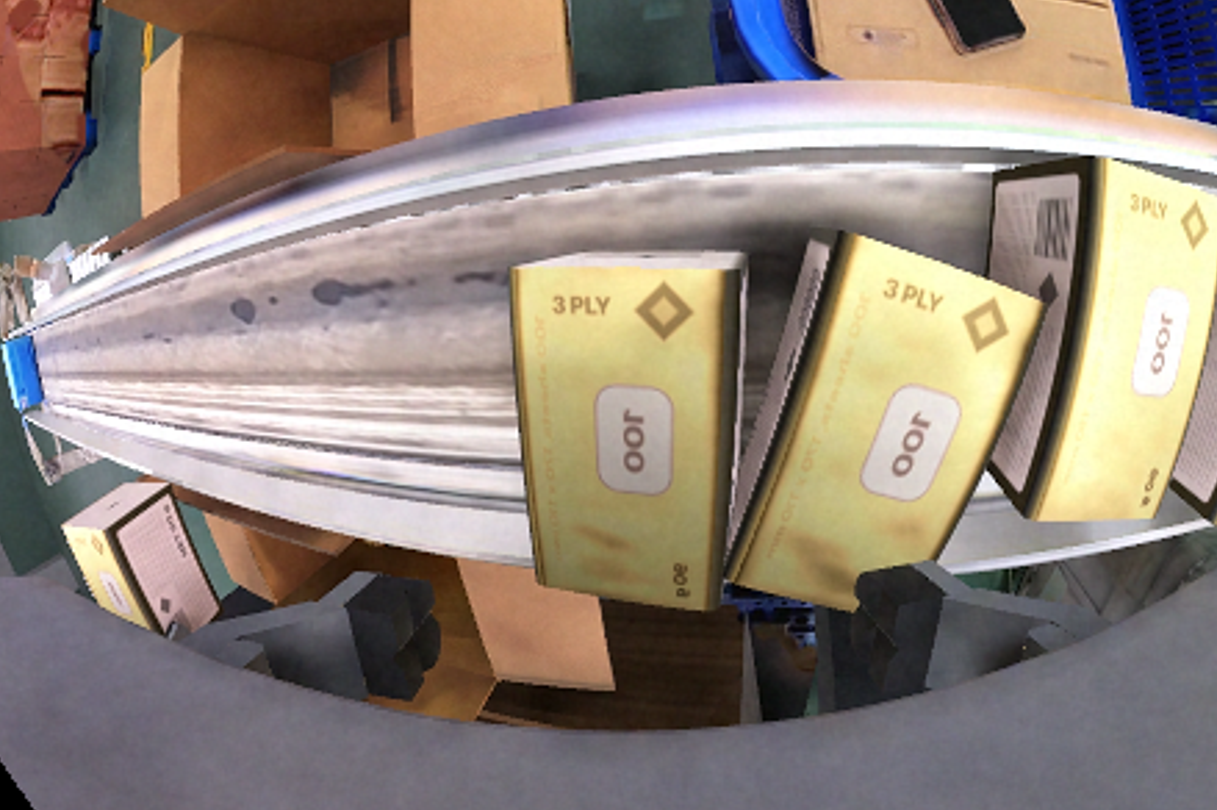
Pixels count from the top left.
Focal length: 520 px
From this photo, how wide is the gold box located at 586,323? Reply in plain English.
Maybe 2.7 inches.

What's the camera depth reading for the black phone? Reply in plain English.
It's 12.4 inches away.

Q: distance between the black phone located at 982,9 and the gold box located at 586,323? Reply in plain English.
About 17.9 inches apart.

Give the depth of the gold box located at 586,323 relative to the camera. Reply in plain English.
The depth is 5.9 inches.

